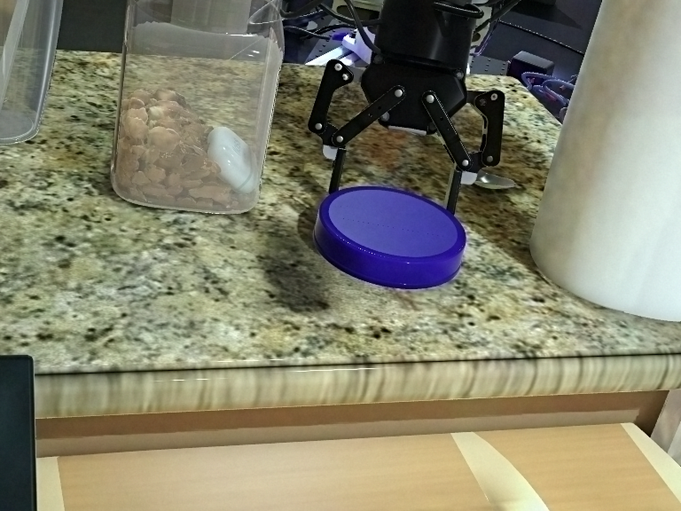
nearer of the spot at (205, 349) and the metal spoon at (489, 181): spot at (205, 349)
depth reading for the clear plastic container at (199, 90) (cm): 83
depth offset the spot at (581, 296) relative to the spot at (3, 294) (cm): 13
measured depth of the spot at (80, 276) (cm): 78
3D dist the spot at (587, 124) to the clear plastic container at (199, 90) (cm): 28
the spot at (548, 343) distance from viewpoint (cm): 82
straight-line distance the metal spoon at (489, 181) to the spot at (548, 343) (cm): 24
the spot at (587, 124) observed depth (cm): 84
